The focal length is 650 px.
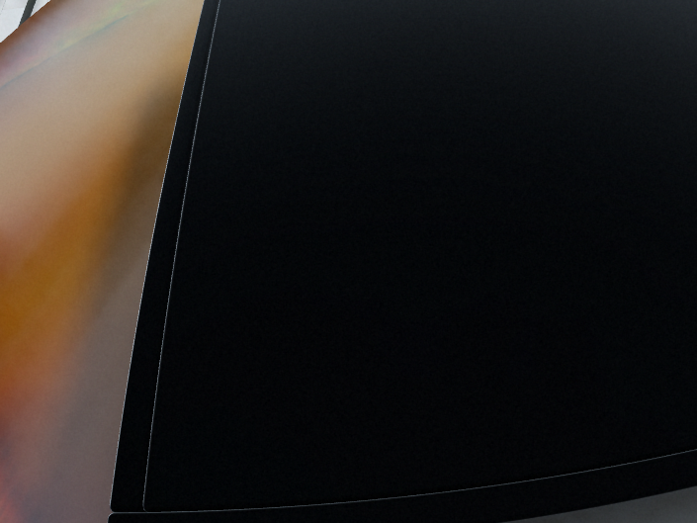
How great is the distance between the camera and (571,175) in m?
0.116

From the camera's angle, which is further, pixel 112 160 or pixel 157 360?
pixel 112 160

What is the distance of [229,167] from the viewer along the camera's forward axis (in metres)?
0.130

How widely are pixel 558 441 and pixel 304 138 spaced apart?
0.080 meters

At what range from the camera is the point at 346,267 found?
0.357 ft

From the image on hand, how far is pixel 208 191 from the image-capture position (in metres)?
0.126

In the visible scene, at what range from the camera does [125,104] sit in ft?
0.916

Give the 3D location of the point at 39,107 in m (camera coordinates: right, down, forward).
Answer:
(-0.154, -0.079, 0.293)

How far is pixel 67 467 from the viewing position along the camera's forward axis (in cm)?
16.3

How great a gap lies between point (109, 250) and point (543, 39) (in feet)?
0.516

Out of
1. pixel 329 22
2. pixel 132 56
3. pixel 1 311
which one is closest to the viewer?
pixel 329 22

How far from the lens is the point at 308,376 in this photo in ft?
0.314

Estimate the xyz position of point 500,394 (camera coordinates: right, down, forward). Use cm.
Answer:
(2.2, 1.9, 9.0)

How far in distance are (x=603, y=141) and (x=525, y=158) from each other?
0.69 inches

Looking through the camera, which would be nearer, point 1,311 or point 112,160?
point 1,311

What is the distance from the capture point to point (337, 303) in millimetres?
104

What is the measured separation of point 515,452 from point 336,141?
0.073m
